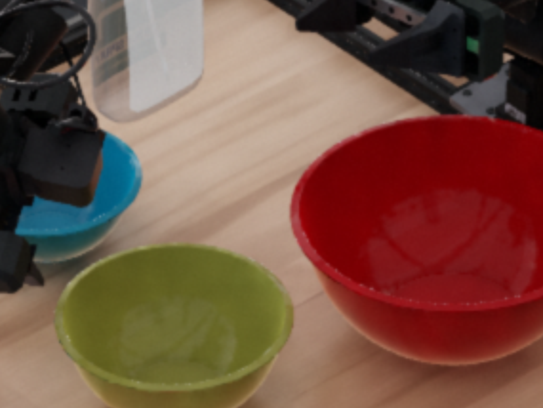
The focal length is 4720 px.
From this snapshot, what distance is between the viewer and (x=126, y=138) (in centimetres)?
399.3

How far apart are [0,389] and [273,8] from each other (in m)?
0.569

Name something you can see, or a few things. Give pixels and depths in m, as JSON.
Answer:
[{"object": "green bowl", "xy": [172, 300], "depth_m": 3.752}, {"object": "red bowl", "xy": [515, 201], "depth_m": 3.827}, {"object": "clear spray bottle", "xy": [136, 79], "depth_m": 3.975}]

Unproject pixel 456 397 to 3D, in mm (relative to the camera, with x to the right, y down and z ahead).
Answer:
(145, 152, 3711)

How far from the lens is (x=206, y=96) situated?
404.0cm

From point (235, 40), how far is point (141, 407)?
0.571m

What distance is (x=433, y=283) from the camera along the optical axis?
12.533 ft

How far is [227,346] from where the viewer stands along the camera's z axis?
3.739 m

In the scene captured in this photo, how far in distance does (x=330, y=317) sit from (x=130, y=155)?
22.0 cm

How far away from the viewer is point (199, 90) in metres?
4.047

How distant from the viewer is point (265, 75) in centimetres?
406.4

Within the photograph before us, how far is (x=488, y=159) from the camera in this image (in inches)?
150.66

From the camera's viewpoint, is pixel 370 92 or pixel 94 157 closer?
pixel 94 157

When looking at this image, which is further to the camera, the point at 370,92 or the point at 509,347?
the point at 370,92

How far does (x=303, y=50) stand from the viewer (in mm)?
4093

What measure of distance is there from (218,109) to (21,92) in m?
0.405

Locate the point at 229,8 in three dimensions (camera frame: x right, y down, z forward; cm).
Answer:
(-3.7, -17.2, 414.6)
